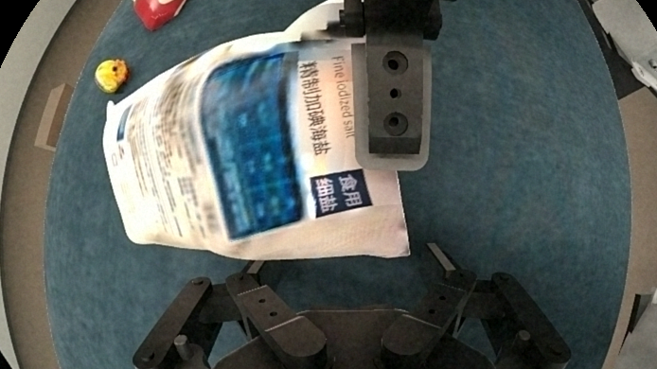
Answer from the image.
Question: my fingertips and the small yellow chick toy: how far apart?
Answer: 11.4 in in a straight line.

